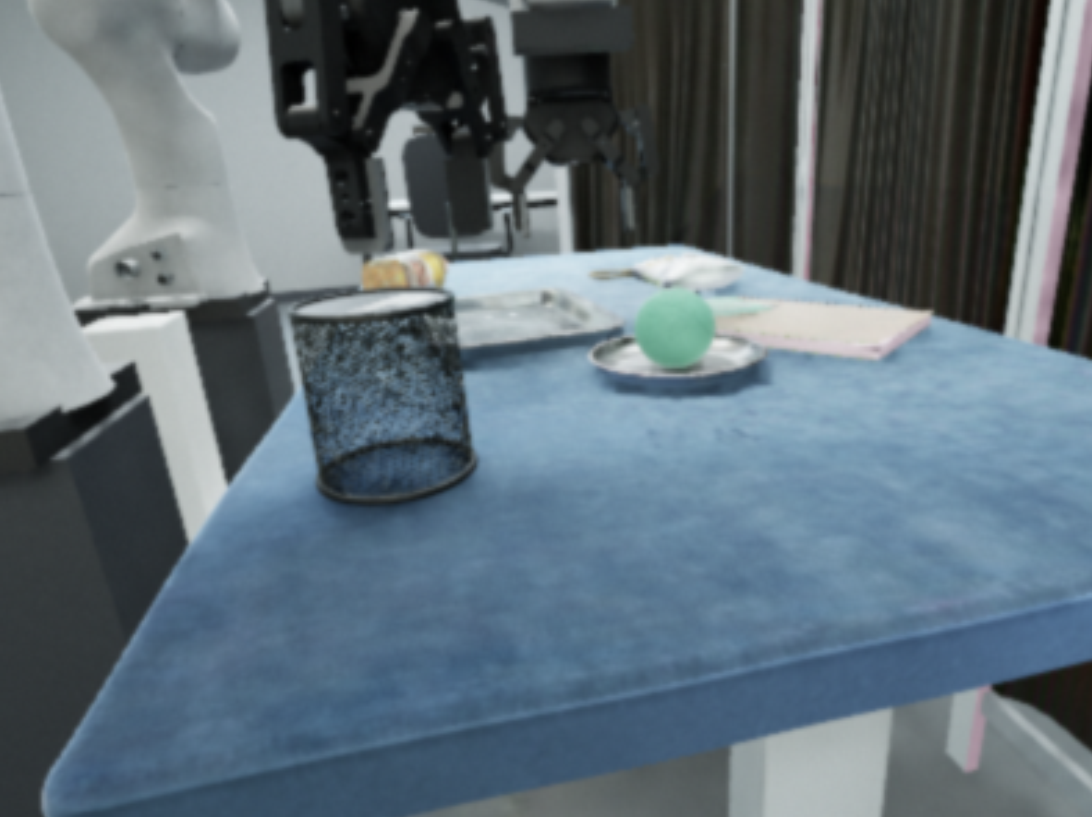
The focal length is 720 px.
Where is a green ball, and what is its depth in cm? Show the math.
Pixel: (666, 322)
Edges: (634, 328), (715, 328)
Size in pixels = 715 − 634 = 81 px
Actual size ≈ 6.0 cm
Distance from the camera = focal length × actual size / size in pixels = 720 × 6.0 / 81 = 53.3 cm
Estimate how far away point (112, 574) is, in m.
0.499
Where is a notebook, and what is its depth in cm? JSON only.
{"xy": [835, 339], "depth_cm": 57.7}
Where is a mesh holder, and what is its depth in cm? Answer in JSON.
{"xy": [372, 317], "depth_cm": 33.1}
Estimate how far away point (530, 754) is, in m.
0.227
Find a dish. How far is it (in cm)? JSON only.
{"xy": [633, 366], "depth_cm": 57.5}
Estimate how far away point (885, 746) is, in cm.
41.5
